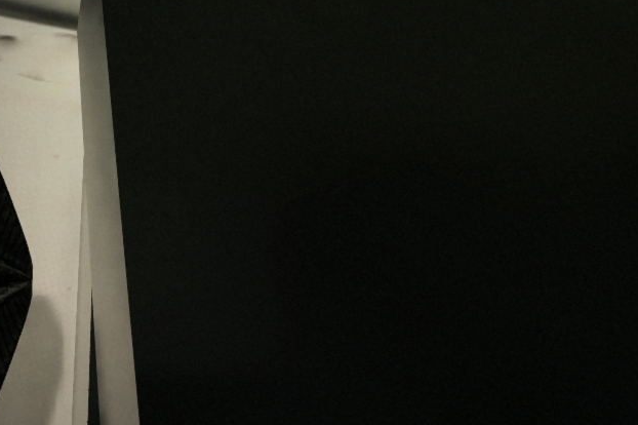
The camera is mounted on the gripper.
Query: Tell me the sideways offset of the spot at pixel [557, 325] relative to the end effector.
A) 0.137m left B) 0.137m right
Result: B) 0.137m right
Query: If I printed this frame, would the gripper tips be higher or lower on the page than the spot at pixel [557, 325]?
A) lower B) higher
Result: B) higher
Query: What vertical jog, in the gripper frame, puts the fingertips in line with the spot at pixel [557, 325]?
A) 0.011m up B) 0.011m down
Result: B) 0.011m down
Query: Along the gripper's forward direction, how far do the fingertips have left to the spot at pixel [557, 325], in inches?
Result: 0.4in
